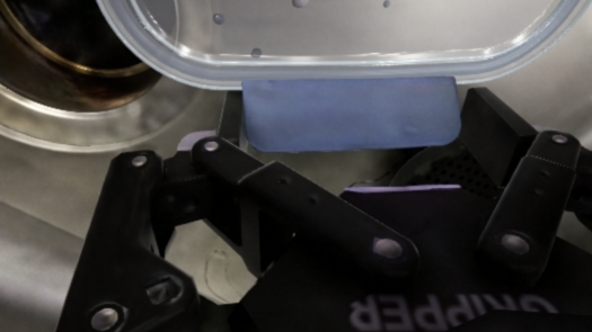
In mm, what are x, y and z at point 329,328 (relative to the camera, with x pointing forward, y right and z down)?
(68, 6, 28)

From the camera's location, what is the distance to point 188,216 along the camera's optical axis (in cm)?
11.3

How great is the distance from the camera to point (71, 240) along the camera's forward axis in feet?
0.637

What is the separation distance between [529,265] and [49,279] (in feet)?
0.688

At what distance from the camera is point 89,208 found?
0.614ft

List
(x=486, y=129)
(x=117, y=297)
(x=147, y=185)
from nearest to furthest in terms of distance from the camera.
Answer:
(x=117, y=297), (x=147, y=185), (x=486, y=129)

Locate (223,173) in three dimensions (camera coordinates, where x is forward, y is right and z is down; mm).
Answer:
(100, -18, 2)

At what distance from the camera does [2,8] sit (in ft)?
0.565

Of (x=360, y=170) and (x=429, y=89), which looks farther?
(x=360, y=170)

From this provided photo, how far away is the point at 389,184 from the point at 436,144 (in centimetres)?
5.3

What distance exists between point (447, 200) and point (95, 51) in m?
0.179

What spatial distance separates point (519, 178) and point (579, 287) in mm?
26

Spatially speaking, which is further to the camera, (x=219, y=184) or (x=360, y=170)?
(x=360, y=170)

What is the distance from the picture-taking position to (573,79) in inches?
6.72

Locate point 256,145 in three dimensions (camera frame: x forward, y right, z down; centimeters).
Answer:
(13.8, -1.4, -0.7)

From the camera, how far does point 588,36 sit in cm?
16.1

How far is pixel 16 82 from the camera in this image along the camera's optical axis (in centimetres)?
16.3

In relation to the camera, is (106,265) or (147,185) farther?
(147,185)

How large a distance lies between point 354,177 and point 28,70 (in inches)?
6.10

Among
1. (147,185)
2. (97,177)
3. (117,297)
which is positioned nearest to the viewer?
(117,297)

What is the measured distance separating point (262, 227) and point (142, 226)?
28mm

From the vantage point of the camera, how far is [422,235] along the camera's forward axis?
0.087 metres

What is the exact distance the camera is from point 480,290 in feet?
0.246
